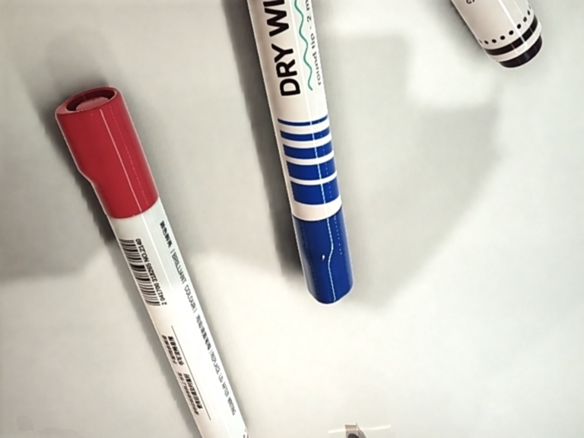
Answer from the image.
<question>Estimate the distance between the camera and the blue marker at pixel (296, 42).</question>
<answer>Around 5.9 inches</answer>
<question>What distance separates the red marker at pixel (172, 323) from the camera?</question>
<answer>Around 7.3 inches</answer>
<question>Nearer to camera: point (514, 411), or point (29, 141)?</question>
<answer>Point (29, 141)</answer>
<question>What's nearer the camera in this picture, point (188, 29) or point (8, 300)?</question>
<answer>Point (188, 29)</answer>
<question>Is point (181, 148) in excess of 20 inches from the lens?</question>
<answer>Nope</answer>
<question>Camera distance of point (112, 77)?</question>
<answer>Around 6.3 inches</answer>
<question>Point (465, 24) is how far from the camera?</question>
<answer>Around 6.9 inches</answer>
